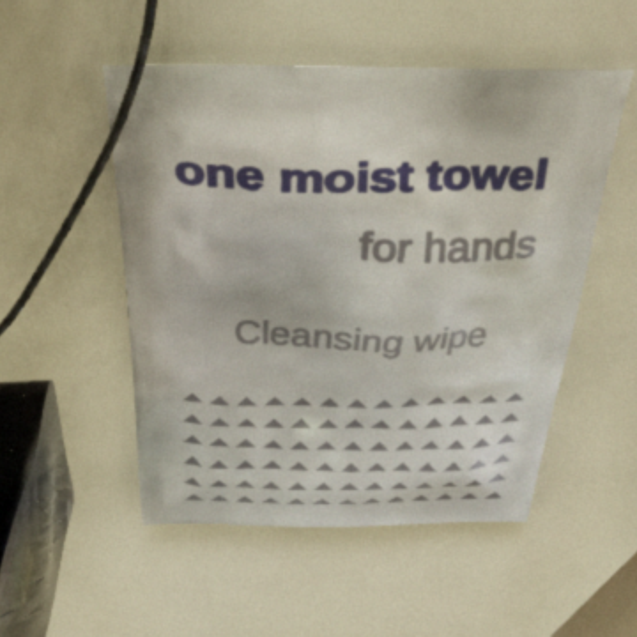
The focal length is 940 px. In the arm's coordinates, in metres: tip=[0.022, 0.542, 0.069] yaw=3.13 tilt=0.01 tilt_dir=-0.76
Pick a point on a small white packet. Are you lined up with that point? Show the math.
Small white packet: pixel (390, 214)
Going straight down, the gripper lands at: (352, 335)
Gap right in the image ≈ 0.004 m
Gap up in the image ≈ 0.020 m
Image right, in the arm's axes = (cos(yaw), sin(yaw)) = (cos(3.13), sin(3.13)) = (-1.000, 0.012)
Image up, in the arm's axes = (-sin(yaw), cos(yaw)) = (-0.012, -1.000)
Move = gap right * image right + gap up * image up = 0.004 * (-1.000, 0.012) + 0.020 * (-0.012, -1.000) = (-0.004, -0.020) m
New position = tip + move = (0.022, 0.542) + (-0.004, -0.020) = (0.018, 0.522) m
Distance to move = sqrt((-0.004)^2 + (-0.020)^2) = 0.02040 m
Lined up (within 0.02 m)? 0.02040 >= 0.02, so no
